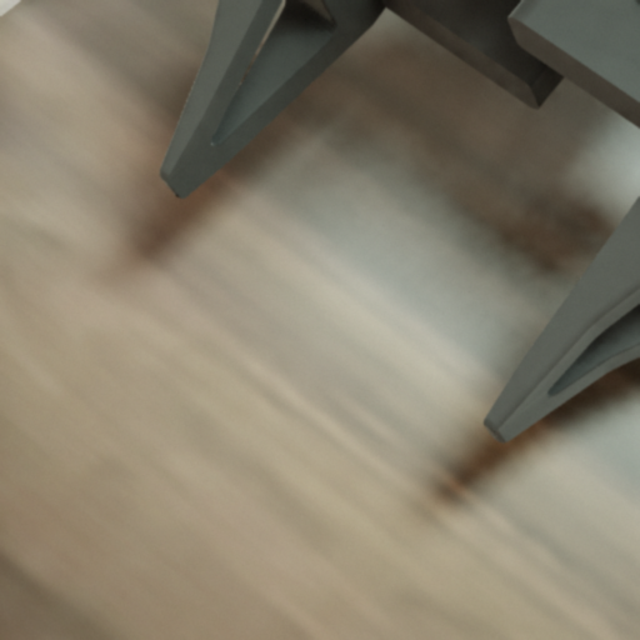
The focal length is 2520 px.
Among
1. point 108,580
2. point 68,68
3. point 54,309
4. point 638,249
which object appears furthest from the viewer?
point 68,68

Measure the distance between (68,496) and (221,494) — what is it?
0.038 m

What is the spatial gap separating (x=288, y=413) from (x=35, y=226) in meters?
0.089

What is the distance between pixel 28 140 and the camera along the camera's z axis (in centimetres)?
68.9

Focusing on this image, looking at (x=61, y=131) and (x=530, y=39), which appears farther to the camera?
(x=61, y=131)

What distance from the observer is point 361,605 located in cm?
61.2

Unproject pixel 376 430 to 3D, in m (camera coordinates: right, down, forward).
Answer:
(0.014, 0.028, 0.639)

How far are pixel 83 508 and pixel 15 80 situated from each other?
13.8 centimetres

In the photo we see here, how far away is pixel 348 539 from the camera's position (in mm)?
622

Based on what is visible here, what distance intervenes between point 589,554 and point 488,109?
0.462 feet

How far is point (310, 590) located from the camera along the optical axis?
0.614 m

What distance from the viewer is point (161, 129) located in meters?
0.692

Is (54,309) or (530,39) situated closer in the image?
(530,39)

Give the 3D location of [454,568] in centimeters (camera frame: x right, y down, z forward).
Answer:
(3.3, 6.1, 61.8)

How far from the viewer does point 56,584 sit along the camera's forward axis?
0.613 meters

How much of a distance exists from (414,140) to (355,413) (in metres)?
0.090

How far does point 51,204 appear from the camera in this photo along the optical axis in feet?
2.221

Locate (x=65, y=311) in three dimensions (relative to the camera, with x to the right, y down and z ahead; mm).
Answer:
(-66, -2, 658)

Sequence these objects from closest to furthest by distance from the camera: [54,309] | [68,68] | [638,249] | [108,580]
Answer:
[638,249] < [108,580] < [54,309] < [68,68]

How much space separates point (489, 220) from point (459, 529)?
0.095 meters

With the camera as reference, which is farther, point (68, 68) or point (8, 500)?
point (68, 68)

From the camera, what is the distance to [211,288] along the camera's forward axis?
2.174 feet

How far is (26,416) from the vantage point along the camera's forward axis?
64.0 centimetres
